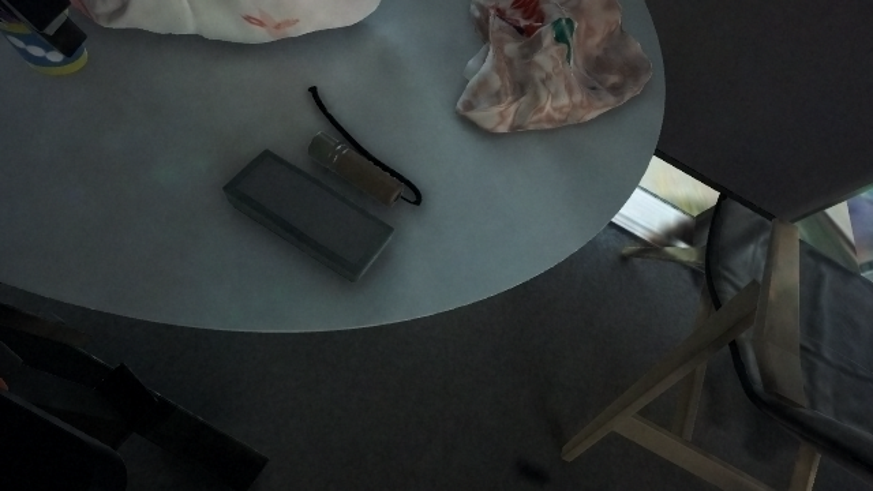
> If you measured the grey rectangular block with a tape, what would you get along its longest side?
12.6 cm.
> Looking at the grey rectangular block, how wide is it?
5.6 cm.
